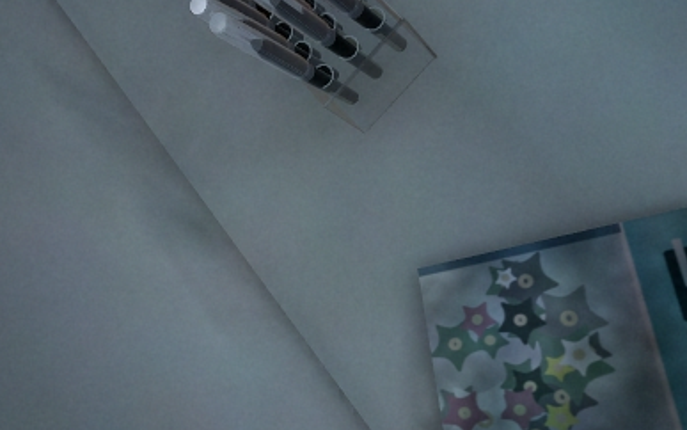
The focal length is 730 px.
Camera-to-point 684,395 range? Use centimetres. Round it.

Somewhere near 34 cm.

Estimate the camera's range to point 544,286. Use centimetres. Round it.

Roughly 38 cm from the viewpoint.

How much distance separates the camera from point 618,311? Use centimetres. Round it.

36 cm or so.

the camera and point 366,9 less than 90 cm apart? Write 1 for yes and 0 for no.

1

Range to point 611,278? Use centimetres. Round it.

Roughly 36 cm from the viewpoint.

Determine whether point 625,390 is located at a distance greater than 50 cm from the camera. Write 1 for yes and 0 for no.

0

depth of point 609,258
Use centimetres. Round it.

Point 609,258 sits about 36 cm away.

